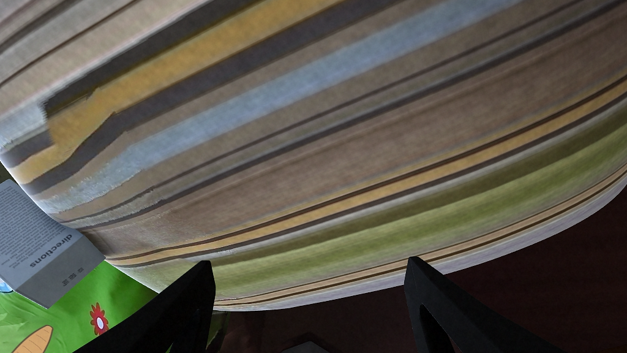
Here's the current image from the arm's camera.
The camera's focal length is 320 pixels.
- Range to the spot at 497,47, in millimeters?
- 135mm
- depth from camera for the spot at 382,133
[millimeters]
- 153mm
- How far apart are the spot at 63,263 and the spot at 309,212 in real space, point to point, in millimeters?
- 158mm
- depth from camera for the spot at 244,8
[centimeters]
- 12.6cm
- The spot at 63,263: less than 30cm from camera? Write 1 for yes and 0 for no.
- 1
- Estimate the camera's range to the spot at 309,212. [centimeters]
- 18.2cm
